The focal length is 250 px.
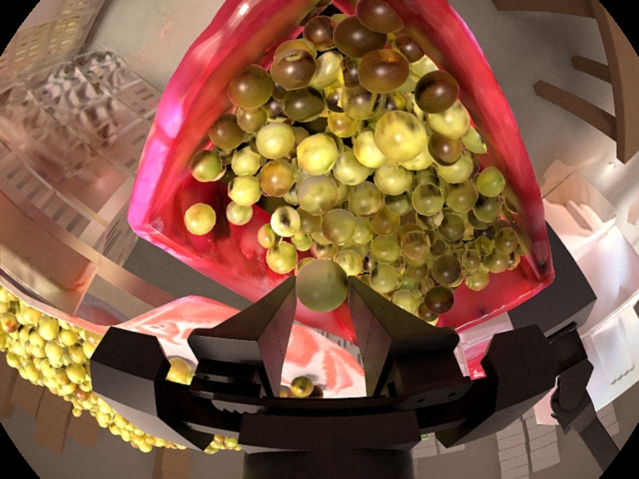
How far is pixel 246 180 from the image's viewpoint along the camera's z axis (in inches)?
8.18

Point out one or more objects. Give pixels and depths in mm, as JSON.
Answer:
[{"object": "round fruit", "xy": [318, 290], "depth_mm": 130}, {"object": "small round fruits", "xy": [399, 178], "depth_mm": 196}]

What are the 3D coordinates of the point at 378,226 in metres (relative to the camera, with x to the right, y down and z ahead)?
(0.057, -0.012, 0.237)

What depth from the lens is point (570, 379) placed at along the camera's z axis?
0.610 ft

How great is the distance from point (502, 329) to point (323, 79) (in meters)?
0.854

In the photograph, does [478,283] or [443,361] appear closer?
[443,361]

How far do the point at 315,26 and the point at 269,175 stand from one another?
0.121 meters

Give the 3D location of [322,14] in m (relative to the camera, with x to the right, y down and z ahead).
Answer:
(0.002, -0.176, 0.143)

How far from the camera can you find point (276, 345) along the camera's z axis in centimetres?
10.3

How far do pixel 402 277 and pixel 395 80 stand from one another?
0.228 m

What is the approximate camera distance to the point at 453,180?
17.5cm

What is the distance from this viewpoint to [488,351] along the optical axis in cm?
6.8

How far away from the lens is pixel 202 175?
0.621 ft

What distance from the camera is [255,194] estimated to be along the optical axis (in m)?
0.213

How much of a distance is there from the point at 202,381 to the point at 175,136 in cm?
13.2

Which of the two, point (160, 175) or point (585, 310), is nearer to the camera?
point (160, 175)

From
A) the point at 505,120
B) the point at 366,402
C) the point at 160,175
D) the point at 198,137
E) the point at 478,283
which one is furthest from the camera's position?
the point at 478,283

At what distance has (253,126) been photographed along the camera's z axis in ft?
0.562
